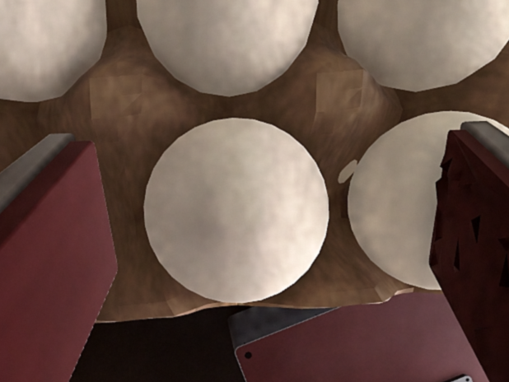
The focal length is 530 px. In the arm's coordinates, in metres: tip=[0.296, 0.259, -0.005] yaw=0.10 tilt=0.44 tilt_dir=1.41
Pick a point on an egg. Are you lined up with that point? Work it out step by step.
Egg: pixel (250, 197)
Where the gripper would land: (253, 203)
Gap right in the picture ≈ 0.000 m
Gap up in the picture ≈ 0.001 m
Picture right, in the arm's axes = (cos(yaw), sin(yaw)) = (cos(0.10), sin(0.10)) = (0.995, 0.100)
Picture up, in the arm's axes = (-sin(yaw), cos(yaw)) = (-0.100, 0.995)
Move = gap right * picture right + gap up * picture up = 0.000 * (0.995, 0.100) + 0.001 * (-0.100, 0.995) = (0.000, 0.001) m
Goal = tip + move = (0.296, 0.259) + (0.000, 0.001) = (0.296, 0.260) m
Distance to move = sqrt(0.000^2 + 0.001^2) = 0.001 m
Lined up (within 0.02 m)? 0.001 < 0.02, so yes
